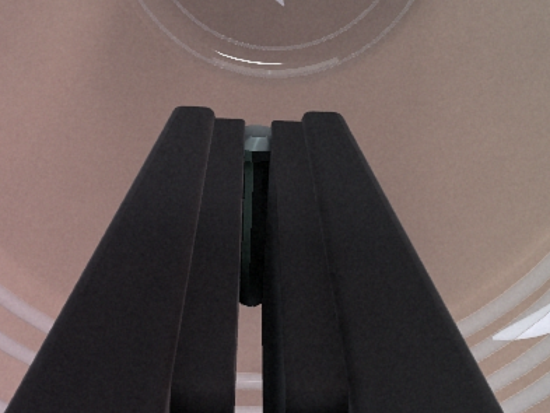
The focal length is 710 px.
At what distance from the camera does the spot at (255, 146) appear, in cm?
Somewhere near 6.7 centimetres.
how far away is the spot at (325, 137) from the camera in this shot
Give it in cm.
Maybe 6.3 centimetres.
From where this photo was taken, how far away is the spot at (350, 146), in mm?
Somewhere near 62 millimetres.
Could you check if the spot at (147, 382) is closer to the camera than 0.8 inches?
No.
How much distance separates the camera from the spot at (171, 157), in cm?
5.7 centimetres.
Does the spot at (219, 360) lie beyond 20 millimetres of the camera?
Yes.
